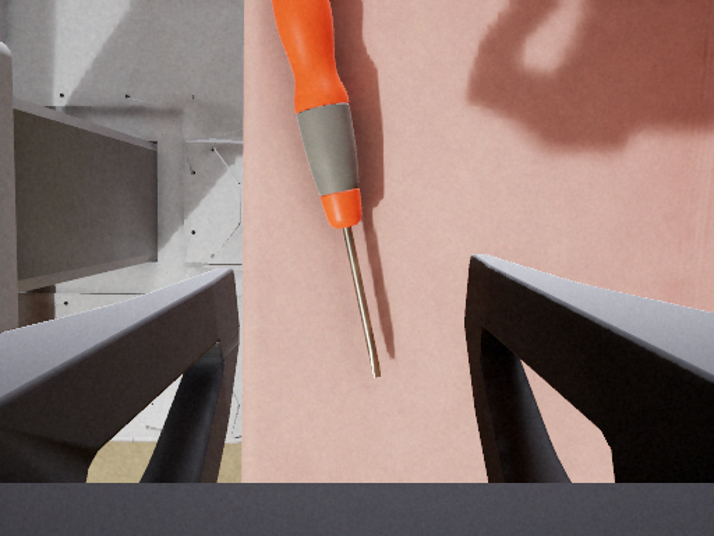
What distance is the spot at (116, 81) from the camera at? 67.2 centimeters
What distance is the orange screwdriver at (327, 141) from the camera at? 17.2 centimeters
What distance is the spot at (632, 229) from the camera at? 18.8 centimeters
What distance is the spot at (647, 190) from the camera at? 18.7 centimeters
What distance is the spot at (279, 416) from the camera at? 19.3 centimeters
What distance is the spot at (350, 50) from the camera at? 18.5 centimeters
